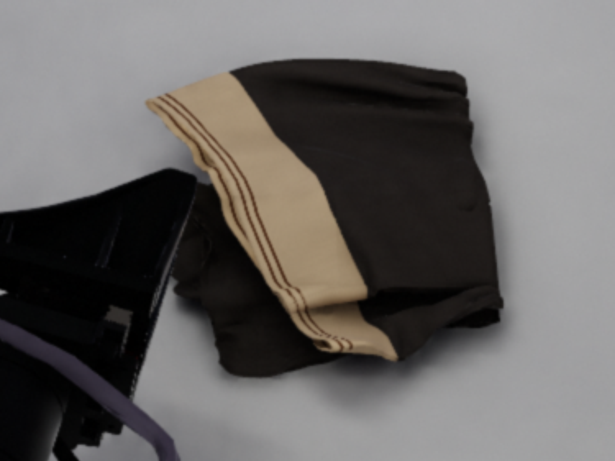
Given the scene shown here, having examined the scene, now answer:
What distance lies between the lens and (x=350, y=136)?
131.5cm

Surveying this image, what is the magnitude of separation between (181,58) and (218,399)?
0.611 feet

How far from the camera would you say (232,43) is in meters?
1.397

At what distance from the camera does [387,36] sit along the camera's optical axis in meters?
1.393

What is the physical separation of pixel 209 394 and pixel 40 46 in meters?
0.210

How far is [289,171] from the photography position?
129.0 centimetres

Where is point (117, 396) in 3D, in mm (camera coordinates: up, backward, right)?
(-59, -1057, -67)

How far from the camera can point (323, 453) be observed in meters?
1.272

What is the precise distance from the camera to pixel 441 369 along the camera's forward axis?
1.291m

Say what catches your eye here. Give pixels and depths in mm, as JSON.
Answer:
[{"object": "dark grey underwear", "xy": [284, 263], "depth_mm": 1271}]

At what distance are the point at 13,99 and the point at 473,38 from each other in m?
0.215

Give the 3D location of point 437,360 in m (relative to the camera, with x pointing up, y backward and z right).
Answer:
(-0.056, -1.294, 0.056)

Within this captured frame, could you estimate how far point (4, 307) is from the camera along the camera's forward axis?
109.5 centimetres

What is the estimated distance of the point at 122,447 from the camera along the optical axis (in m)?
1.280
